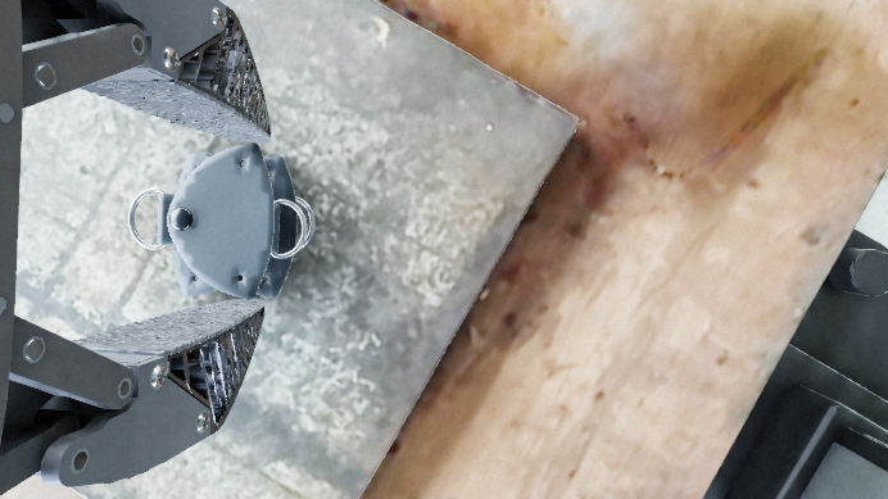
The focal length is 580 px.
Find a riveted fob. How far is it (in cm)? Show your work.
Location: (225, 194)
Edge pixels: (186, 261), (255, 142)
Size in the image = √((255 - 186)² + (261 - 142)²) = 138 px
True size ≈ 4.7 cm
Depth = focal length · true size / size in the image = 580 · 4.7 / 138 = 19.8 cm
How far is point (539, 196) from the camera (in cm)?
23.5
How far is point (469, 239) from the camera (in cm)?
22.1
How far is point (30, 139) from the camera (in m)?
0.230
